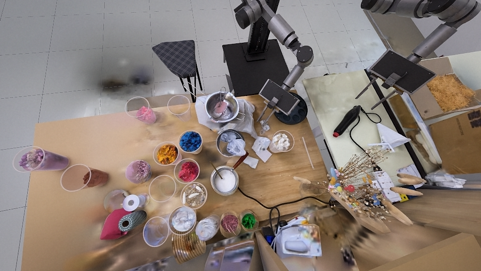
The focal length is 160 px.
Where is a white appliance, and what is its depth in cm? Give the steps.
Position in the image: (309, 243)
Edge pixels: (280, 242), (320, 240)
Apparent size = √((320 − 280)² + (242 − 240)²) = 40 px
Physical size ≈ 14.5 cm
Distance from the camera = focal length × physical size / apparent size = 160 × 14.5 / 40 = 58.0 cm
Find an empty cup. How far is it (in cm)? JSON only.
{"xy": [167, 186], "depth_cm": 69.0}
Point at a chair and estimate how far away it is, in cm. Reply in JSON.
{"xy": [174, 51], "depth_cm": 104.1}
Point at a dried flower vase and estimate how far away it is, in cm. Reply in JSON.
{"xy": [378, 227], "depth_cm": 40.4}
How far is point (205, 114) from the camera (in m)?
0.675
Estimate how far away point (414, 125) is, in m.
0.771
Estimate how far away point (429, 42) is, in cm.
48.2
